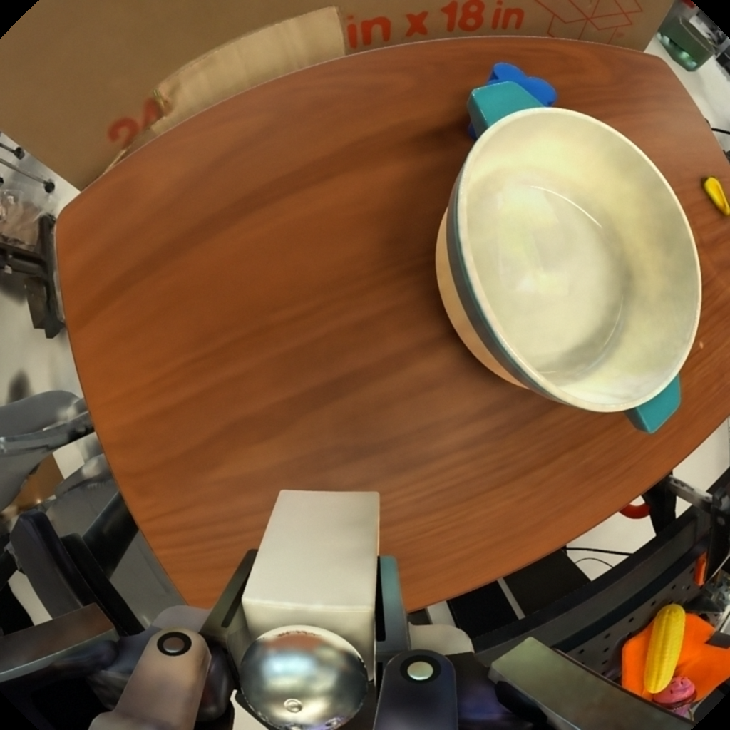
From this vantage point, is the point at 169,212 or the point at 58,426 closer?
the point at 169,212

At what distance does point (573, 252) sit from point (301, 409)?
168 millimetres

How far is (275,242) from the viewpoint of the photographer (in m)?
0.158

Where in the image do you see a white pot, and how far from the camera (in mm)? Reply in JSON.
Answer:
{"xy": [565, 233], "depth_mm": 153}

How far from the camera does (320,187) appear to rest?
0.514 ft

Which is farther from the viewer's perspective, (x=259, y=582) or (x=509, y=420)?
(x=509, y=420)

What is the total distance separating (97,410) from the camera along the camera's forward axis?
0.163 metres

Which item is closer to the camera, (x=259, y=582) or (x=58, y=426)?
(x=259, y=582)

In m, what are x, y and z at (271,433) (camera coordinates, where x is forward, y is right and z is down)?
(0.162, -0.047, 0.034)

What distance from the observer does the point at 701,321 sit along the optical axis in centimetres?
15.6

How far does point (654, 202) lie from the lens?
107mm

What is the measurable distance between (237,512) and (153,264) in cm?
14.7

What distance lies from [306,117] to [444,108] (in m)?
0.080

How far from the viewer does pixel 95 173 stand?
0.542 feet

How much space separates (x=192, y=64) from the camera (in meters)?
0.132

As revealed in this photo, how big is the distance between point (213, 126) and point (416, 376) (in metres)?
0.191

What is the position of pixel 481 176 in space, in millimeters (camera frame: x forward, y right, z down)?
(141, 57, -93)

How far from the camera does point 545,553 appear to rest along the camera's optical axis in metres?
0.164

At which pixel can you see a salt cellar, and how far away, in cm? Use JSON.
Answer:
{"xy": [311, 644], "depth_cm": 4.6}
